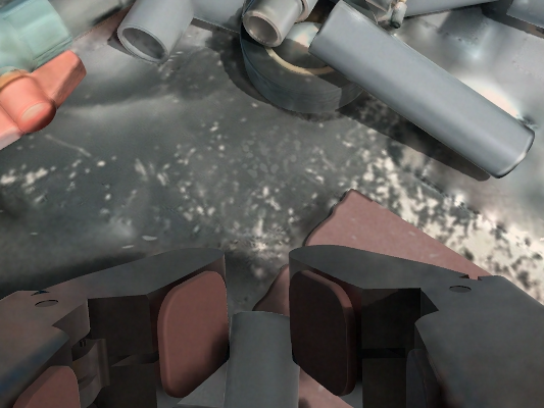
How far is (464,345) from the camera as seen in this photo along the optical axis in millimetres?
100

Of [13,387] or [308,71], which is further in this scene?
[308,71]

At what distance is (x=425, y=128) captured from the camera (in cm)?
24.5

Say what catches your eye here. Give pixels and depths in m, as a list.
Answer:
- long grey pipe [471, 130]: 0.236 m

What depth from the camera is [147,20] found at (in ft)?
0.869

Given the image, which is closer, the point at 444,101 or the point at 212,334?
the point at 212,334

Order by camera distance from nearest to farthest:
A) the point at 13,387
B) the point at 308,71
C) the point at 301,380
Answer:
the point at 13,387
the point at 301,380
the point at 308,71

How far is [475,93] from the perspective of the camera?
23.9 cm

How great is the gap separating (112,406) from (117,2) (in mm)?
212

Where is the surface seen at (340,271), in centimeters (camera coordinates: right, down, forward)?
(1.8, 1.8, 15.2)

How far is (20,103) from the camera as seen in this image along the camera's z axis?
253 millimetres

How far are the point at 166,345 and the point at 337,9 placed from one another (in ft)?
0.507

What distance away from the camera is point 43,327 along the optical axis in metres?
0.117

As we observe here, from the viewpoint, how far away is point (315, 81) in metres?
0.256

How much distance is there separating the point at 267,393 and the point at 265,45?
0.156 m

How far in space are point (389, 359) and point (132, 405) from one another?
0.213ft

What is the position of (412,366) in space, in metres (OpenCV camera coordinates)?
(0.026, 0.029, 0.104)

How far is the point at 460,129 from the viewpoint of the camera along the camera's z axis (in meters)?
0.236
